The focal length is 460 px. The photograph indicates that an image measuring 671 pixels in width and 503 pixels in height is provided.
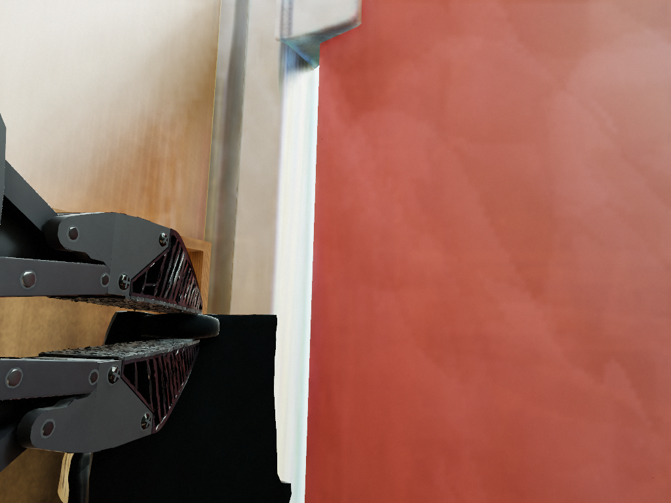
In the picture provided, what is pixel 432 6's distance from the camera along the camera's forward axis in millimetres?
371

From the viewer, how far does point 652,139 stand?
282 mm

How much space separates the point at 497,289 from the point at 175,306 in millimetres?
228

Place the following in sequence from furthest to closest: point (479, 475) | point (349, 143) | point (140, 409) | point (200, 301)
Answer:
point (349, 143) > point (479, 475) > point (200, 301) > point (140, 409)

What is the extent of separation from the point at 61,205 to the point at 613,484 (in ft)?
1.23

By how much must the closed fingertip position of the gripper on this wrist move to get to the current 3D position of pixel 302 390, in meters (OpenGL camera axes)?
(0.034, -0.094, -0.214)

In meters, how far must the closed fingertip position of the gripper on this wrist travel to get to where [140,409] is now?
0.06

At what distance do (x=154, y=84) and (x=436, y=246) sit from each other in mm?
250

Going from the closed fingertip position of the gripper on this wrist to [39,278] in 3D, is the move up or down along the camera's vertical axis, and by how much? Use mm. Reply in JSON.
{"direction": "up", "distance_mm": 27}

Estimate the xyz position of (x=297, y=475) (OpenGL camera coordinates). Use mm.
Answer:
(-34, -197, -401)

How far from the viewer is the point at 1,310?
0.813 ft

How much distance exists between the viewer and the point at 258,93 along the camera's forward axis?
0.41 metres

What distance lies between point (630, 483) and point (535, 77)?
0.27 metres

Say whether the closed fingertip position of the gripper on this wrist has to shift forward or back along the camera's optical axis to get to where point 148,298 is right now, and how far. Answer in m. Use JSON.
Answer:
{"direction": "back", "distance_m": 0.057}

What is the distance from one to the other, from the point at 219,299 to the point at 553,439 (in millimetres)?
273

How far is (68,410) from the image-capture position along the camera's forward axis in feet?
0.36

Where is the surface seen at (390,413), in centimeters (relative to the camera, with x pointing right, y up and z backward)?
(4.1, -12.1, -34.0)

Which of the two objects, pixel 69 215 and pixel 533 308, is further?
pixel 533 308

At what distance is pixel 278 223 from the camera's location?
1.300ft

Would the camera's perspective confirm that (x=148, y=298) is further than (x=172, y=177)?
No

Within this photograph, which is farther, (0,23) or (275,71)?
(275,71)

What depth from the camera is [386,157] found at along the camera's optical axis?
372 millimetres

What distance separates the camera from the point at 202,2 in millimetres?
403

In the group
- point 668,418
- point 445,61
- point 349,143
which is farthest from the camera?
point 349,143

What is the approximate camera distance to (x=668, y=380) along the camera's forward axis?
261 millimetres

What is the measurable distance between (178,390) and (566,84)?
1.008ft

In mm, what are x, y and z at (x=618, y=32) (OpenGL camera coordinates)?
(187, 144, -300)
